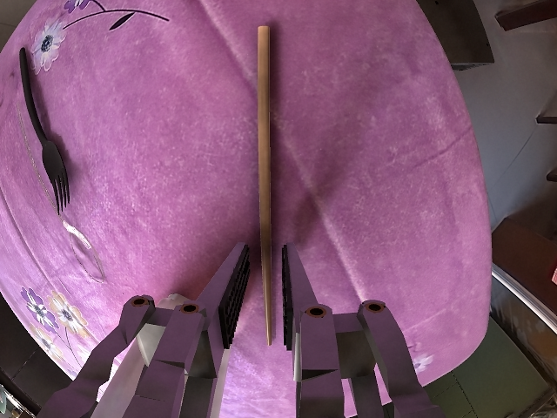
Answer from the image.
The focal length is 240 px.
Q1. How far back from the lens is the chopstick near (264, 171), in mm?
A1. 136 mm.

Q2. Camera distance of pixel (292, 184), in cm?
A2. 14.5 cm.

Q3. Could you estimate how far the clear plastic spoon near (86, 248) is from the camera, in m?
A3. 0.158 m.

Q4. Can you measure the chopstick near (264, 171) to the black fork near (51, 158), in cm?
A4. 17.7 cm.

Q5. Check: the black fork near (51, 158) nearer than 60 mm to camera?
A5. No.

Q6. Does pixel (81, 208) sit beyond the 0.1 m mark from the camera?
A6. Yes.

